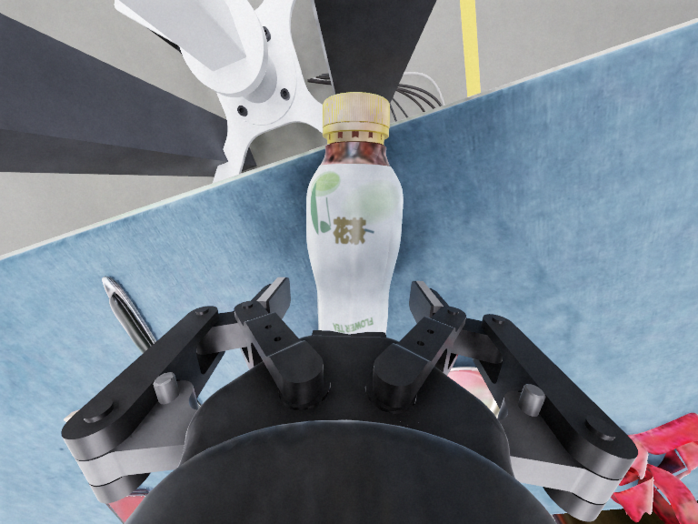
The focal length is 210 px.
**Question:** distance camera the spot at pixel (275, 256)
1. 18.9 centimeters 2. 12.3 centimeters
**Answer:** 1

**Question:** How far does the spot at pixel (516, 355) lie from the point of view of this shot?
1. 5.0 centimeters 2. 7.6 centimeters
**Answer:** 2

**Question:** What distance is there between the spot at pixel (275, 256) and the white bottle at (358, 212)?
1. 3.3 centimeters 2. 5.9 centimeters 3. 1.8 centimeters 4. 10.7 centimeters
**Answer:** 4

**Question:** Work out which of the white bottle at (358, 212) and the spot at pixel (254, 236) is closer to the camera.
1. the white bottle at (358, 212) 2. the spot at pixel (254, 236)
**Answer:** 1

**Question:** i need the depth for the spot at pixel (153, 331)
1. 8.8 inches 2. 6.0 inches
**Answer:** 1

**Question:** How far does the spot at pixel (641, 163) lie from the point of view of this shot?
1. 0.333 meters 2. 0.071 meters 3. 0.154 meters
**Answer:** 3

